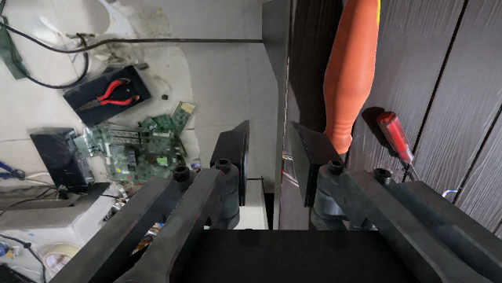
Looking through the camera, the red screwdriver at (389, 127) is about 174 millimetres away.
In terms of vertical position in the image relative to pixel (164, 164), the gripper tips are further up.
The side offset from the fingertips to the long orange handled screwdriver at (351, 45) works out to 48 millimetres to the right.
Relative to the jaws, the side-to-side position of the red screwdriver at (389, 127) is 95 millimetres to the right.
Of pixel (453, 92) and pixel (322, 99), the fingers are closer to pixel (322, 99).
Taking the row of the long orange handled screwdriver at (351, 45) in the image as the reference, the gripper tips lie below it.
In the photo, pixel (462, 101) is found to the right of the gripper.
